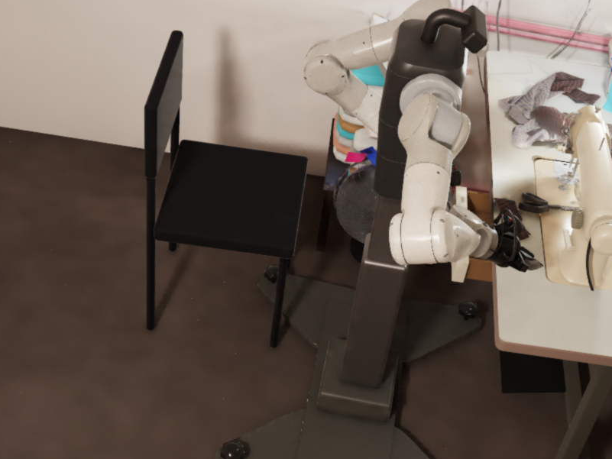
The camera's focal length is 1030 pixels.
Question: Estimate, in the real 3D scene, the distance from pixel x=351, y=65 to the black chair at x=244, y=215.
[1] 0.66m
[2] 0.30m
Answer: [1]

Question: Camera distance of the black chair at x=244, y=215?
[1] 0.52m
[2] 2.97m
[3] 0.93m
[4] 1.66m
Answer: [2]

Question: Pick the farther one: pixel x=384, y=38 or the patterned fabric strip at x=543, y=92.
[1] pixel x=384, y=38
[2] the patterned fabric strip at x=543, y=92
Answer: [2]

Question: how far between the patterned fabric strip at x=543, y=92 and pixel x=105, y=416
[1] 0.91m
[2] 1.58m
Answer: [2]

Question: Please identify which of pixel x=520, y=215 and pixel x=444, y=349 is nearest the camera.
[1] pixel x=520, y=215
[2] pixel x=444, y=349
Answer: [1]

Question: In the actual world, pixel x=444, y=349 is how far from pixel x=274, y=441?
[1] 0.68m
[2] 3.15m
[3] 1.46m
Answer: [1]

